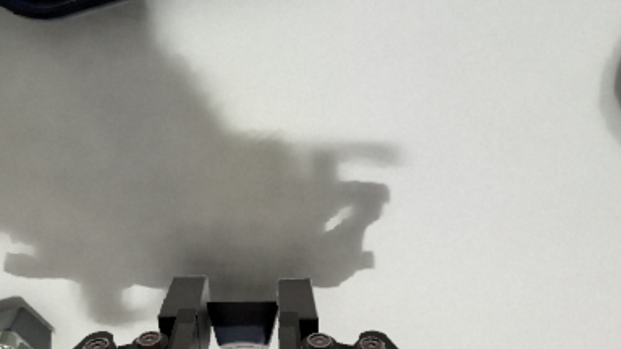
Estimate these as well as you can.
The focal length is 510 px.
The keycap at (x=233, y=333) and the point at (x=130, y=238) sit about 3.4 centimeters from each other.
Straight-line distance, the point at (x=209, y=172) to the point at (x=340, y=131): 3.0 centimeters.
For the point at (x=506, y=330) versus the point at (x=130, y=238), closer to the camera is the point at (x=130, y=238).
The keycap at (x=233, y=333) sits 11.8 centimeters from the camera.
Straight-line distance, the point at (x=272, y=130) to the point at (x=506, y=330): 9.8 centimeters.
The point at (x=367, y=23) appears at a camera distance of 9.2 centimeters.
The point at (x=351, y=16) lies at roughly 9.1 centimeters from the camera.
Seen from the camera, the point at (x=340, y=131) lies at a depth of 10.5 centimeters.
